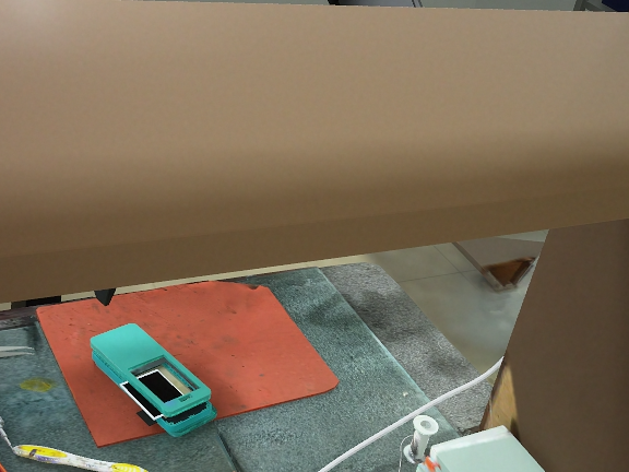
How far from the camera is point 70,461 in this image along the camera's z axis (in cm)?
77.0

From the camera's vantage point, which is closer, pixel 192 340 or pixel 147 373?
pixel 147 373

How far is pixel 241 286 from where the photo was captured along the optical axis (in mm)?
1031

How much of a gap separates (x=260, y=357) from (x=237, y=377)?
0.131 feet

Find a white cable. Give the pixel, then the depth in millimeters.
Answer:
(431,403), 856 millimeters

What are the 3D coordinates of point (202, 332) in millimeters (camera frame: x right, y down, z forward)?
(-114, 99, 951)

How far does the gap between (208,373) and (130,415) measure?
0.310ft

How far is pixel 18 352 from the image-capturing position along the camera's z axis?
0.88m

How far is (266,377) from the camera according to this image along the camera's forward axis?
0.91m

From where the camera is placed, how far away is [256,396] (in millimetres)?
885

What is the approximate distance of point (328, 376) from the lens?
928mm

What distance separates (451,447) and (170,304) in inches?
13.28

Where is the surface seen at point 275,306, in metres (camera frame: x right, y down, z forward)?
(-0.042, 0.077, 1.012)

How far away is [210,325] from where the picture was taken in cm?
96.4

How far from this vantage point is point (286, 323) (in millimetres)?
989

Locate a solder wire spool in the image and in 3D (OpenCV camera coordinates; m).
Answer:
(413, 455), at (0.091, 0.202, 0.851)

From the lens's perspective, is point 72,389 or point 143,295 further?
point 143,295

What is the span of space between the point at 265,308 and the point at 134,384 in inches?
8.20

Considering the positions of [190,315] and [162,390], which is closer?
[162,390]
